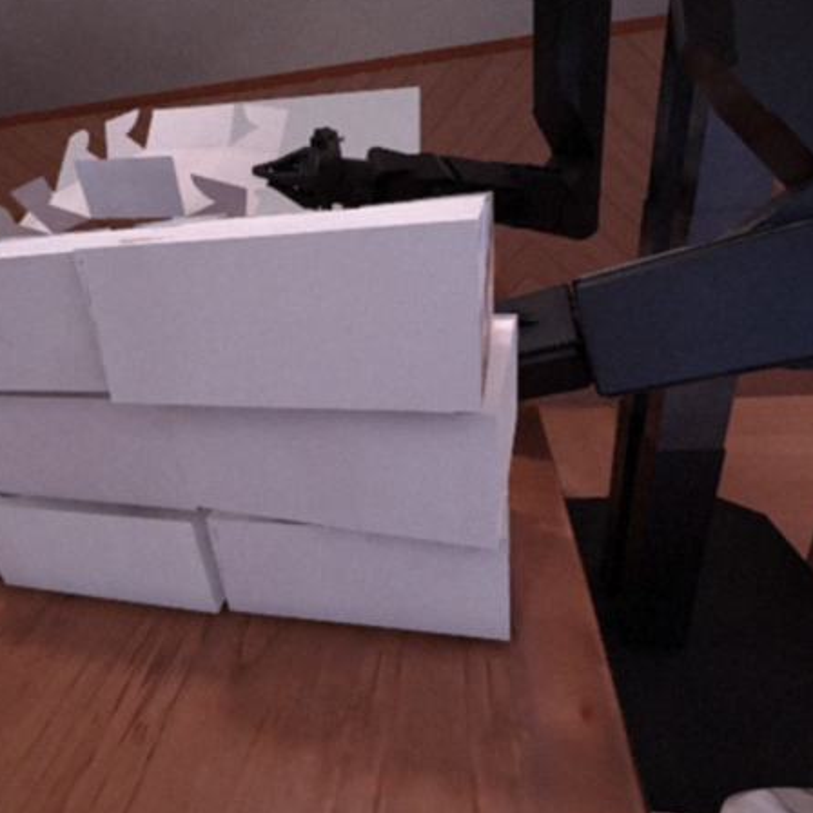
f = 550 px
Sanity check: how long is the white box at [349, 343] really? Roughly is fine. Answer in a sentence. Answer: I'd guess 16 cm.
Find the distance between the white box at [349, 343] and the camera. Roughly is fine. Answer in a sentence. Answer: The white box at [349, 343] sits about 21 cm away.
